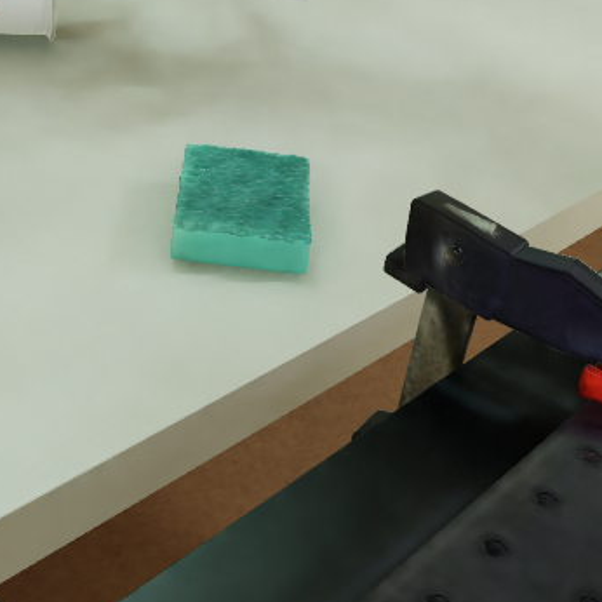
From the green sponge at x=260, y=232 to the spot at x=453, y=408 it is 20.8 cm.
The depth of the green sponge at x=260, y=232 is 54.9 cm.
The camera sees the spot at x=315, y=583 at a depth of 29.2 cm.
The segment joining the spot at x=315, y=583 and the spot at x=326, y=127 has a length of 43.8 cm.
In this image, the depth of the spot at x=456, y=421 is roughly 35.5 cm.
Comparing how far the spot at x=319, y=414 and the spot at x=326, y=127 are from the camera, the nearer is the spot at x=326, y=127.
